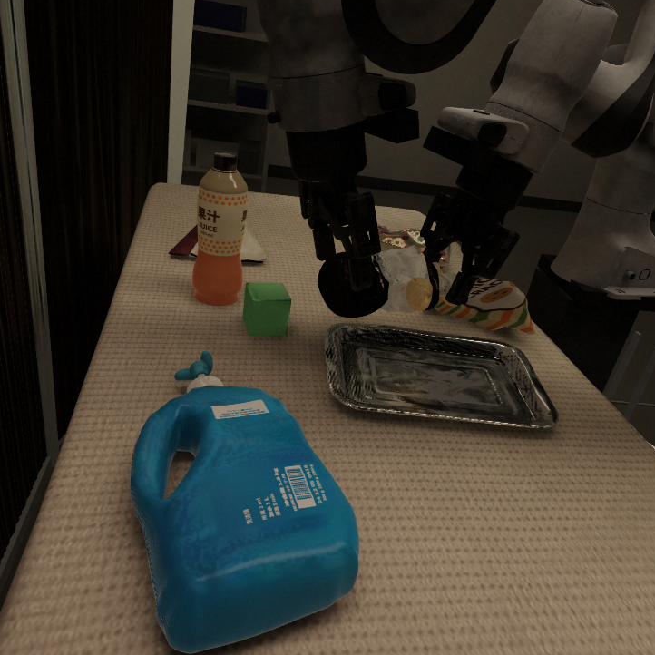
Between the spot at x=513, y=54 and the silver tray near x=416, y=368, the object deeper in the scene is the silver tray near x=416, y=368.
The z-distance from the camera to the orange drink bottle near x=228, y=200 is 70.7 cm.
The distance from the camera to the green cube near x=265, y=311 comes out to 70.7 cm.
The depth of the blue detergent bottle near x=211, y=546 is 36.5 cm.
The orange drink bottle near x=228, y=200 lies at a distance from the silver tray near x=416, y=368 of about 31.1 cm.
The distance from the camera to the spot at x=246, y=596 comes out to 34.6 cm.
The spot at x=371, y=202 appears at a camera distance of 52.9 cm.
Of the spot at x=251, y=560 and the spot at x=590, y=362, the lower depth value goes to the spot at x=251, y=560.
